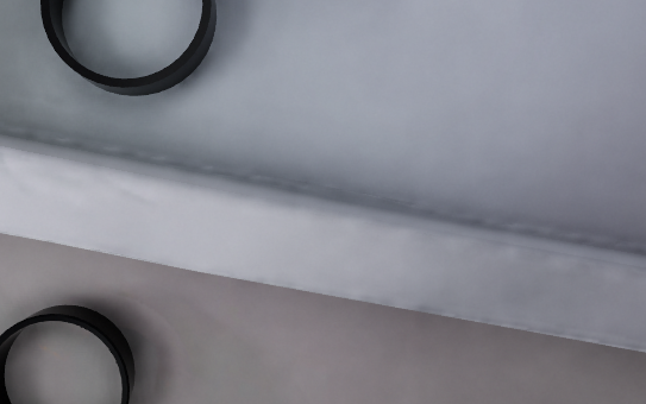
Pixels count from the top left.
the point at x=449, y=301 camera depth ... 103 millimeters
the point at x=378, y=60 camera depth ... 122 millimeters
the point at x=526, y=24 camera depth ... 128 millimeters
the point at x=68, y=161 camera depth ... 87 millimeters
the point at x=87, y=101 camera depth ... 108 millimeters
